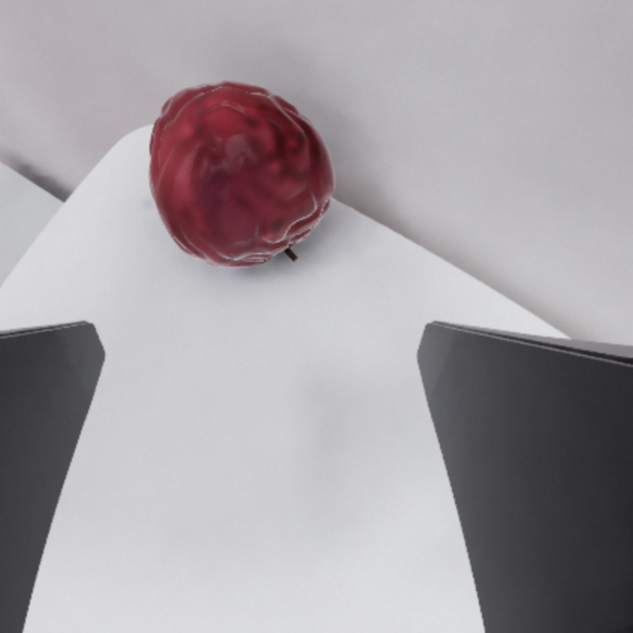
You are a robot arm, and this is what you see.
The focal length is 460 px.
[request] Determine whether the red apple is narrower than 0.04 meters. Return a boolean.
[reply] false
